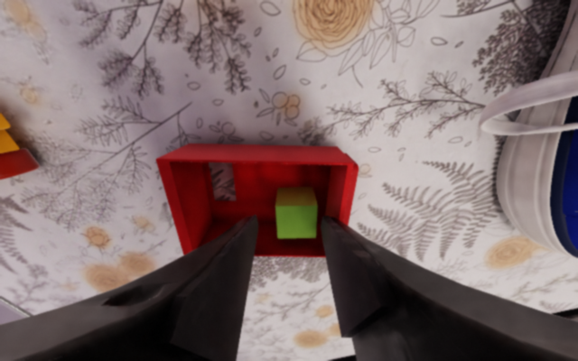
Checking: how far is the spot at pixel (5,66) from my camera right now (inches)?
4.0in or so.
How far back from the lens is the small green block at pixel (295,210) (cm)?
I'd say 10.9cm.
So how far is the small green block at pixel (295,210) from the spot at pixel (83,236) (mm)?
It's about 183mm.
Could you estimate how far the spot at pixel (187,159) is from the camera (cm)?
About 9.0cm from the camera.
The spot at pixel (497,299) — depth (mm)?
About 36mm from the camera.
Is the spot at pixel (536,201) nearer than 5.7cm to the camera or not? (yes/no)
no
